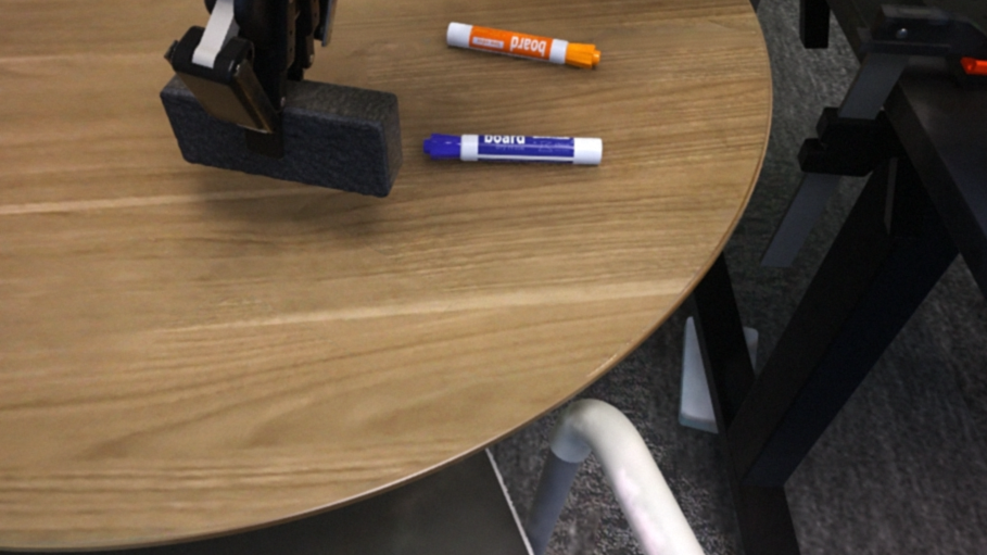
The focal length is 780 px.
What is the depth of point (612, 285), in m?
0.467
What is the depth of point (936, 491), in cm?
113.0
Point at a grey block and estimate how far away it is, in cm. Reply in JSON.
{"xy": [328, 152], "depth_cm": 40.9}
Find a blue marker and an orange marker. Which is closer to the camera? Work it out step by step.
Blue marker: at (544, 149), depth ~ 52.5 cm
Orange marker: at (500, 41), depth ~ 60.8 cm
Depths: 52.5 < 60.8
Closer to the camera: blue marker
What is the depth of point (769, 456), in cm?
96.7
